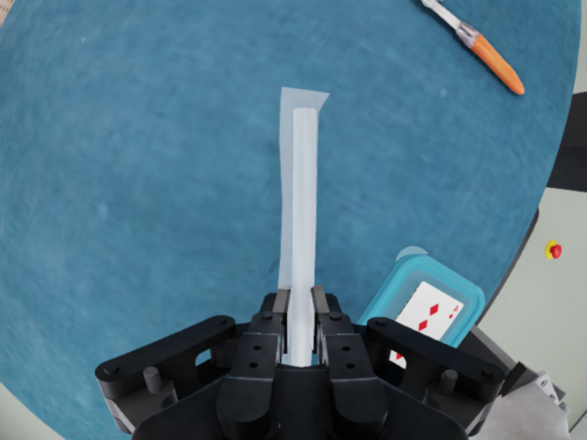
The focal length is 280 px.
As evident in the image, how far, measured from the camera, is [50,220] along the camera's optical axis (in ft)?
0.720

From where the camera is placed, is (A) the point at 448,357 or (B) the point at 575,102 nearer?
(A) the point at 448,357

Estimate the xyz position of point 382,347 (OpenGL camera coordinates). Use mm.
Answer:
(34, -50, -99)

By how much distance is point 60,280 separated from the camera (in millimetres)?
230

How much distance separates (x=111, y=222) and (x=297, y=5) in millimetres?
248

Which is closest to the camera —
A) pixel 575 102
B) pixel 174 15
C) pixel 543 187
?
pixel 174 15

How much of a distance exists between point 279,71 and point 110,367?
0.702 feet

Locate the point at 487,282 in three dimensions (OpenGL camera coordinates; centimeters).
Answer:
(19.2, -6.2, -23.1)

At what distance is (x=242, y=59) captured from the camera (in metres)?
0.199

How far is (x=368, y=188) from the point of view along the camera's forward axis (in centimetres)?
21.6

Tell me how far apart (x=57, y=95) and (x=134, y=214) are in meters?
0.160

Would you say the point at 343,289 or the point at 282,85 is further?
the point at 343,289

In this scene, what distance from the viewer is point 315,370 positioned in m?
0.078

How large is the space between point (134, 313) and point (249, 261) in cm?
13.2

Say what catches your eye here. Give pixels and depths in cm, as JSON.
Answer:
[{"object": "ladle", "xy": [465, 33], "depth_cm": 18.0}]

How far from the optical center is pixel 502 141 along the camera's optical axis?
20.8 cm

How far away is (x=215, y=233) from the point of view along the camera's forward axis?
0.728 feet

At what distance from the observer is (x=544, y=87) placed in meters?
0.197
